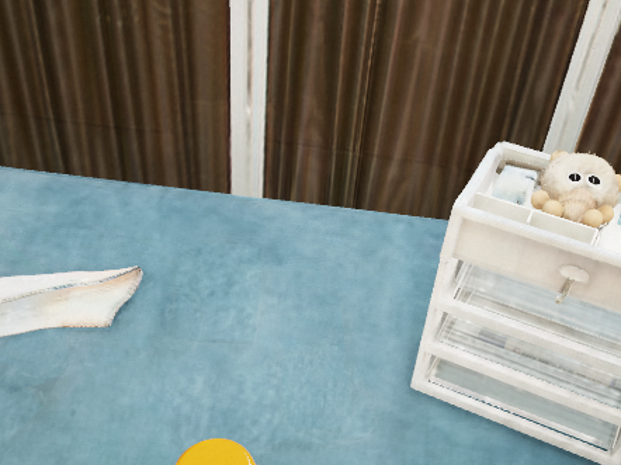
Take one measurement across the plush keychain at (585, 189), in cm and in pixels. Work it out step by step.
Actual size ≈ 7.0 cm
Endpoints: (543, 173), (619, 203)
Apparent size = √((619 - 543)² + (203 - 173)²) = 82 px
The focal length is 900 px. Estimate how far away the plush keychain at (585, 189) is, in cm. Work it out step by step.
Depth = focal length · actual size / apparent size = 900 · 7.0 / 82 = 76.8 cm
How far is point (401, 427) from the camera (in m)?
0.904
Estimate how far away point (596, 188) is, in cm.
78.5
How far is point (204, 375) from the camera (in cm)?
94.6
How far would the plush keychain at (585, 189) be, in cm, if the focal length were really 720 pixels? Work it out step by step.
Depth = focal length · actual size / apparent size = 720 · 7.0 / 82 = 61.5 cm
